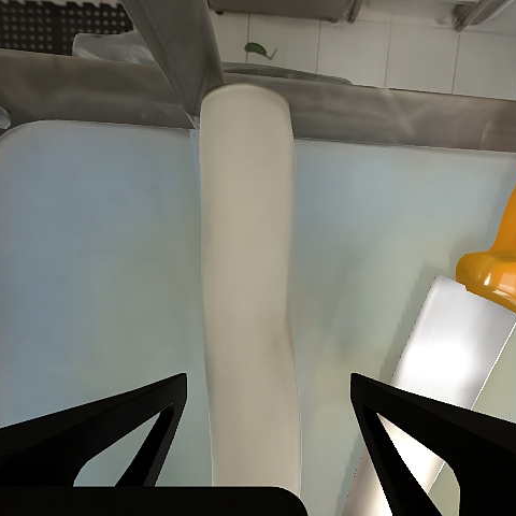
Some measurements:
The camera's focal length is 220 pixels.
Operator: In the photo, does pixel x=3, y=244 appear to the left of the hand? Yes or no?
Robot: Yes.
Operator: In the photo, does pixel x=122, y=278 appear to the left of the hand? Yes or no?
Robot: Yes.
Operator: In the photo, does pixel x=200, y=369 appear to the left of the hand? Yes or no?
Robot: Yes.
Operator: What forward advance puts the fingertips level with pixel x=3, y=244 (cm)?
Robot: That'd be 1.1 centimeters.
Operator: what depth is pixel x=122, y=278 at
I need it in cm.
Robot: Depth: 11.9 centimeters.
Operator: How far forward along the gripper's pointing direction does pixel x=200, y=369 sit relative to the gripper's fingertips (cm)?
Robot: Roughly 1.4 centimeters.
